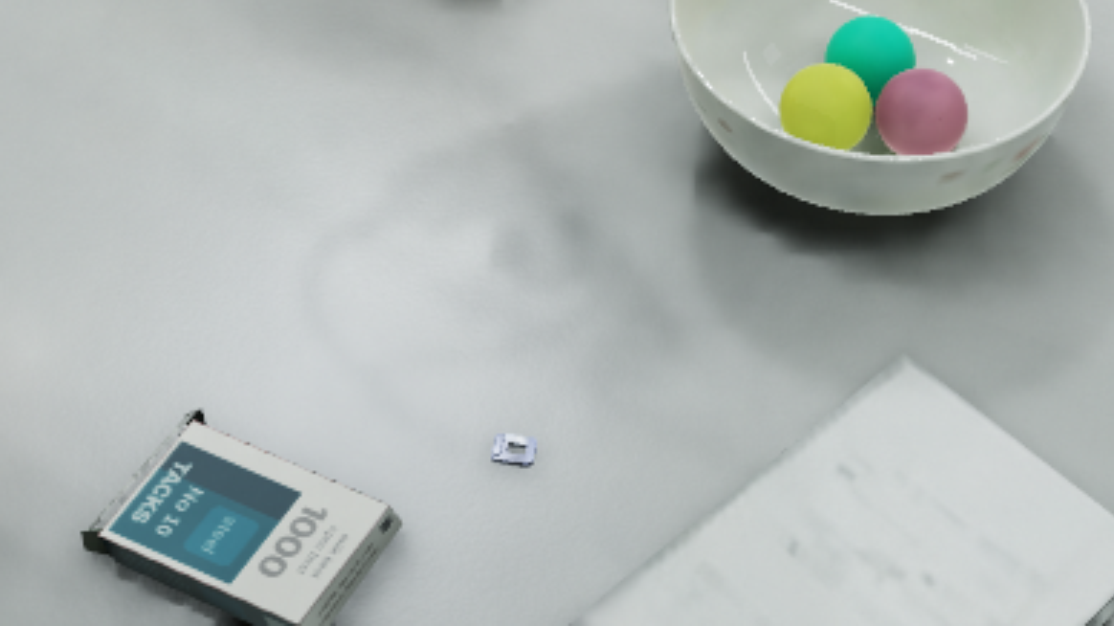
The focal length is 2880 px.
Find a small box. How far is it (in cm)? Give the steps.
Pixel: (274, 544)
Endpoints: (204, 602), (278, 456)
Span in the image = √((278 − 204)² + (602 − 456)²) = 164 px
Real span ≈ 6.1 cm
Distance from the camera = focal length × real span ÷ span in the image = 2880 × 6.1 ÷ 164 = 107.1 cm
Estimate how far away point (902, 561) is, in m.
1.081
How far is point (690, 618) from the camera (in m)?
1.055
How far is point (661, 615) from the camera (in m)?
1.055
